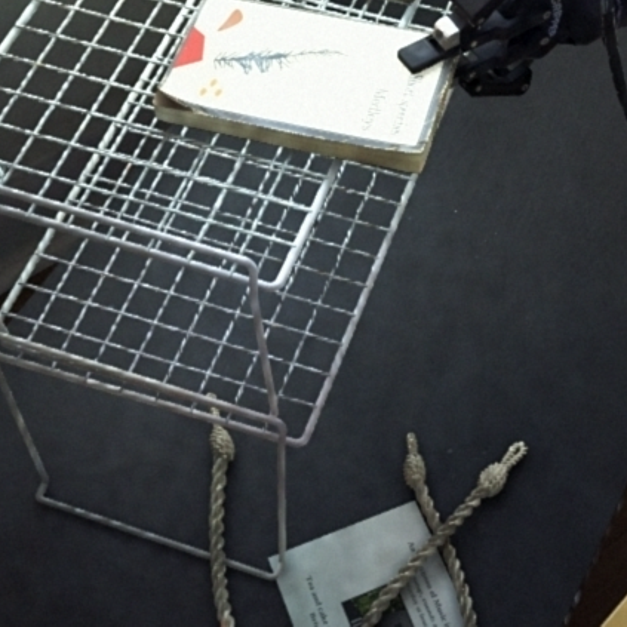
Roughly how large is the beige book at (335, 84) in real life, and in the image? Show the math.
Real span: about 17.9 cm
Endpoints: (176, 52), (442, 107)
Span in the image = sqrt((442 - 176)^2 + (107 - 52)^2) = 272 px
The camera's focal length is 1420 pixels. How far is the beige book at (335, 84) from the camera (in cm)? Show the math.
Distance = focal length * real span / span in the image = 1420 * 17.9 / 272 = 93.4 cm
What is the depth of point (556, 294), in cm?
129.6
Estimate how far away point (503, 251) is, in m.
1.32
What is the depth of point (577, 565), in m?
1.13
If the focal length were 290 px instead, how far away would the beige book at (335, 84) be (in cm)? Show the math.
Distance = focal length * real span / span in the image = 290 * 17.9 / 272 = 19.1 cm
